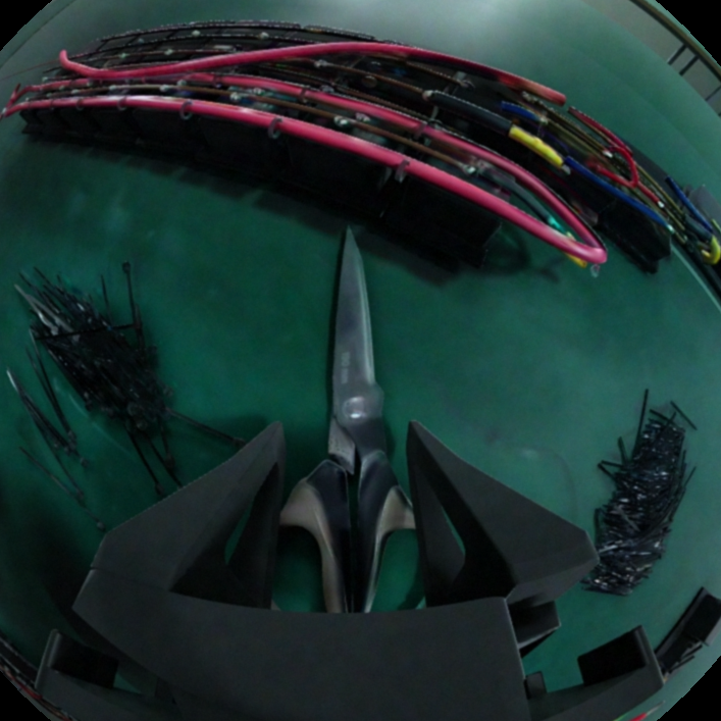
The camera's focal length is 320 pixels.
the scissors located at (361, 416) observed depth (millimetres) = 122
point (512, 66) camera range (millimetres) = 156
point (236, 234) camera distance (millimetres) = 133
